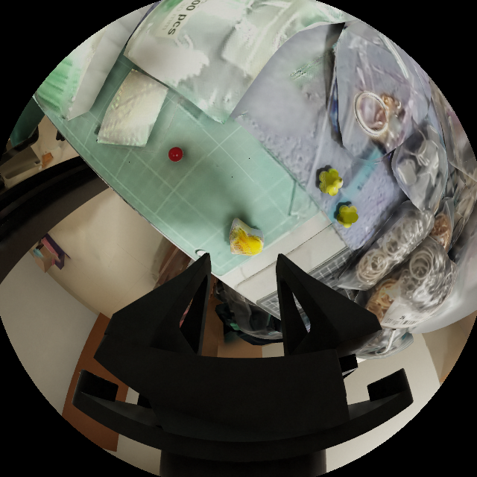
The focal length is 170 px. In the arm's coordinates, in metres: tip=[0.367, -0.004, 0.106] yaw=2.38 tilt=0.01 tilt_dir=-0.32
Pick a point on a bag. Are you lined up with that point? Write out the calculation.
Bag: at (373, 109)
Going straight down, the gripper lands at: (243, 241)
Gap right in the picture ≈ 0.090 m
Gap up in the picture ≈ 0.112 m
Picture right, in the arm's axes = (cos(yaw), sin(yaw)) = (cos(2.38), sin(2.38)) = (-0.724, 0.690)
Picture up, in the arm's axes = (-sin(yaw), cos(yaw)) = (-0.690, -0.724)
Move = gap right × picture right + gap up × picture up = 0.090 × (-0.724, 0.690) + 0.112 × (-0.690, -0.724) = (-0.142, -0.019) m
Goal = tip + move = (0.367, -0.004) + (-0.142, -0.019) = (0.225, -0.023) m
Length of the move = √((-0.142)² + (-0.019)²) = 0.143 m
Lined up (within 0.02 m)? 0.143 ≥ 0.02, so no
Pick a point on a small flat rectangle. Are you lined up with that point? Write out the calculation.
Small flat rectangle: at (121, 121)
Going straight down, the gripper lands at: (243, 241)
Gap right in the picture ≈ -0.087 m
Gap up in the picture ≈ 0.099 m
Picture right, in the arm's axes = (cos(yaw), sin(yaw)) = (cos(2.38), sin(2.38)) = (-0.724, 0.690)
Picture up, in the arm's axes = (-sin(yaw), cos(yaw)) = (-0.690, -0.724)
Move = gap right × picture right + gap up × picture up = -0.087 × (-0.724, 0.690) + 0.099 × (-0.690, -0.724) = (-0.005, -0.132) m
Goal = tip + move = (0.367, -0.004) + (-0.005, -0.132) = (0.362, -0.136) m
Length of the move = √((-0.005)² + (-0.132)²) = 0.132 m
Lined up (within 0.02 m)? 0.132 ≥ 0.02, so no
